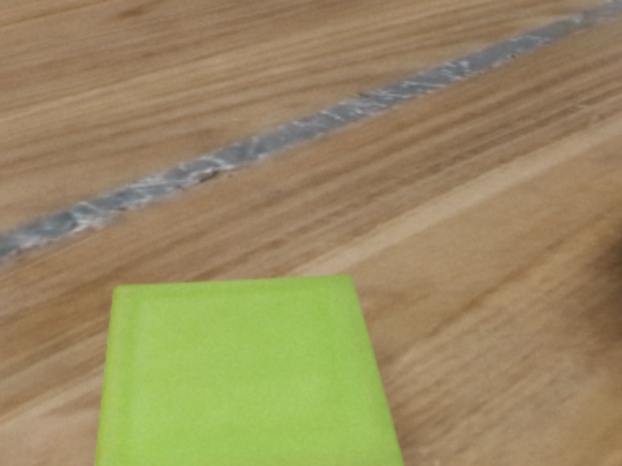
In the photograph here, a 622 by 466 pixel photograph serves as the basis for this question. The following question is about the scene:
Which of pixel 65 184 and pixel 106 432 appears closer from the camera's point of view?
pixel 106 432

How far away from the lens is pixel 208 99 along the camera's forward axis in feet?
1.16

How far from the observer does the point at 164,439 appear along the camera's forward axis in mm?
129

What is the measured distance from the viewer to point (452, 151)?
1.060 feet

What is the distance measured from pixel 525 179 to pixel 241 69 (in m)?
0.16

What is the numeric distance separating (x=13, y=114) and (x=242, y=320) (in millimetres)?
232

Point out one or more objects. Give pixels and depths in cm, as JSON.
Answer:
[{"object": "green block", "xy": [276, 450], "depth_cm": 12.8}]

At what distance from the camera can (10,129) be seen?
324 millimetres

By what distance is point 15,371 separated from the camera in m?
0.21

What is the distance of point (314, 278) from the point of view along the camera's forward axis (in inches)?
6.59

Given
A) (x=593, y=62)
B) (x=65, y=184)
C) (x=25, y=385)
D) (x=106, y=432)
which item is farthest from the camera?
(x=593, y=62)

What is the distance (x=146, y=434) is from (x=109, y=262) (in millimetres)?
132

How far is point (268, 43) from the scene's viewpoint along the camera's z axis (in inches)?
16.21

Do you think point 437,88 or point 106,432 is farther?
point 437,88

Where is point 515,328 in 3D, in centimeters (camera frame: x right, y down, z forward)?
(6.4, 3.0, 23.6)

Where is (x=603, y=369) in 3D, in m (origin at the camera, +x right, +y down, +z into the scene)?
(0.086, 0.041, 0.224)

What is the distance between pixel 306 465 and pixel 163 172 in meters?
0.20

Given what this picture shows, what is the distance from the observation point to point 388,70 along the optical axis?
1.271ft
